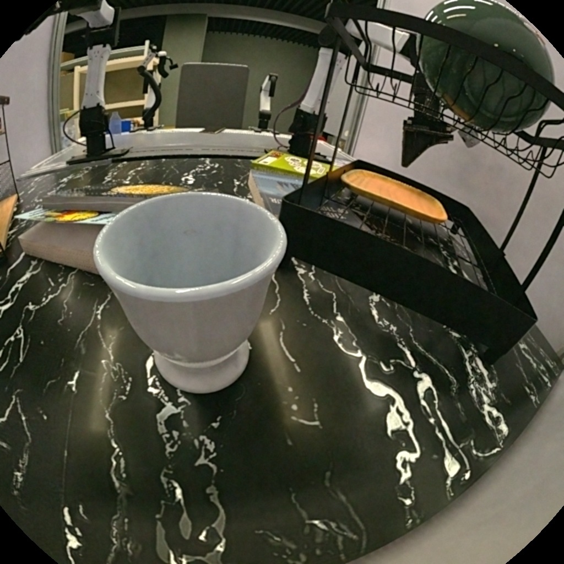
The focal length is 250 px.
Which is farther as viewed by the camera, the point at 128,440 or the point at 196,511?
the point at 128,440

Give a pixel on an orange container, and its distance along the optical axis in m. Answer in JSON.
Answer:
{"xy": [421, 209], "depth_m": 0.352}

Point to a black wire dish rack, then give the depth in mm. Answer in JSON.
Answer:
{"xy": [374, 256], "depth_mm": 193}

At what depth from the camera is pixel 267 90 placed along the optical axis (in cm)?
105.3

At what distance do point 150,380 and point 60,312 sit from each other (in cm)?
11.4

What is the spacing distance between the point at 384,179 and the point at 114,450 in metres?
0.576

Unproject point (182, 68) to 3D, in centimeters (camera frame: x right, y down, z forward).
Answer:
(-63.7, -136.3, 107.0)

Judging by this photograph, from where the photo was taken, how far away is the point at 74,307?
0.161 meters

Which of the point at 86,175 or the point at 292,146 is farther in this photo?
the point at 292,146

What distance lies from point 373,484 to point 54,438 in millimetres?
197

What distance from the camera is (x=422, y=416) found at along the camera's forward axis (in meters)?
0.143

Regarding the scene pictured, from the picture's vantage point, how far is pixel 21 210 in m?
0.266

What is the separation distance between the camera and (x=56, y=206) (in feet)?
0.671

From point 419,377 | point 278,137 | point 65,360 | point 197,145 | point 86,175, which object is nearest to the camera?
point 65,360

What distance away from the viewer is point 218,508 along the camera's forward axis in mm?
87

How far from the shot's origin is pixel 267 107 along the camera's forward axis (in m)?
1.079

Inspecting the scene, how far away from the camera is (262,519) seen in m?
0.086

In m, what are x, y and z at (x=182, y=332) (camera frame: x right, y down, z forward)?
(-0.038, 0.019, 0.088)

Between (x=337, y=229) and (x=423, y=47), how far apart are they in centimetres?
20.5

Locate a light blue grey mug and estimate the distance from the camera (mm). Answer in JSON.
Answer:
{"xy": [212, 250], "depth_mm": 150}

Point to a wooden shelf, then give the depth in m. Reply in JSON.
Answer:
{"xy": [14, 200], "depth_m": 0.261}
